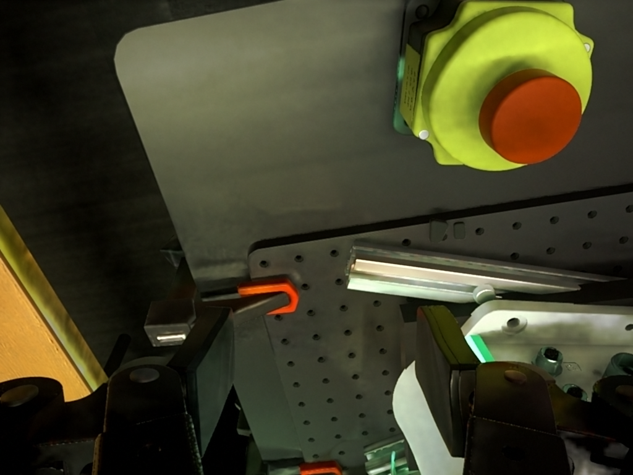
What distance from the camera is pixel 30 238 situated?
1304 mm

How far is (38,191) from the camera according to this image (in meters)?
1.230

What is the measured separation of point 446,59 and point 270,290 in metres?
0.191

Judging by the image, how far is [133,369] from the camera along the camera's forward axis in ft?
0.290

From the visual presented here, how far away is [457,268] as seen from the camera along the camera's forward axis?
1.037 feet

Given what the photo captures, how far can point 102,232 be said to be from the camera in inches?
51.22

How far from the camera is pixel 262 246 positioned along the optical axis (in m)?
0.330

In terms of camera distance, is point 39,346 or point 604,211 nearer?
point 604,211

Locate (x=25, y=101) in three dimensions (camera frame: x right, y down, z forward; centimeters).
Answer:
(-68.9, -32.3, 110.8)

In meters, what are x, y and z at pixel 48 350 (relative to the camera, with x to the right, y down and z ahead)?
(-0.210, 0.089, 0.367)

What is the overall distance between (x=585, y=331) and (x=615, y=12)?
19.6cm

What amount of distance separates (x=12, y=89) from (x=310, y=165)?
3.600 ft

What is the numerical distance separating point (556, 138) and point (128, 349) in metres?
1.563

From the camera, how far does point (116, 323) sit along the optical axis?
1.472 m

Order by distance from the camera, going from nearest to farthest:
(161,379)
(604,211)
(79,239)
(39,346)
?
(161,379) < (604,211) < (39,346) < (79,239)

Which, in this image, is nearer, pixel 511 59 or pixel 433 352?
pixel 433 352

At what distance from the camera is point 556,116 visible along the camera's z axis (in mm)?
200

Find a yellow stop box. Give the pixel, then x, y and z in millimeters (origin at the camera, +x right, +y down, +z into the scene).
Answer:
[476,89], at (76, -70, 222)
